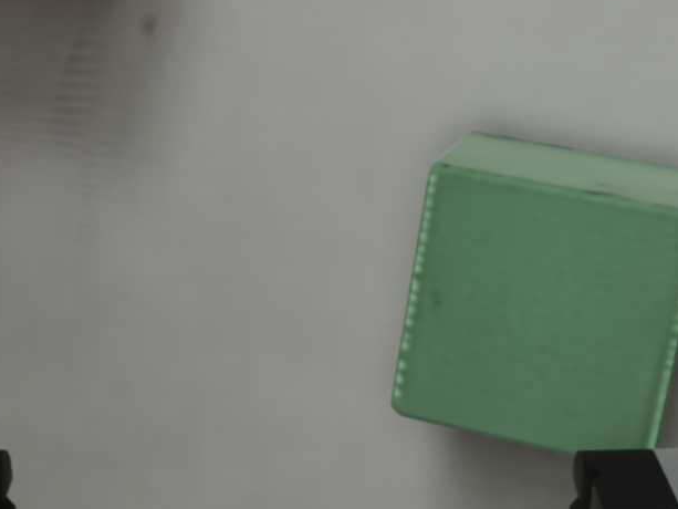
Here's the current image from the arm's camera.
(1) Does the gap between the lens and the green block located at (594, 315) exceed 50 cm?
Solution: No.
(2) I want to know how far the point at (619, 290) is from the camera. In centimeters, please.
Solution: Approx. 22.3 cm.
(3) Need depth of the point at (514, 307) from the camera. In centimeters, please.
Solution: Approx. 22.8 cm.
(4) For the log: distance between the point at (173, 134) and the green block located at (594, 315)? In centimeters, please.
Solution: Approx. 10.7 cm.
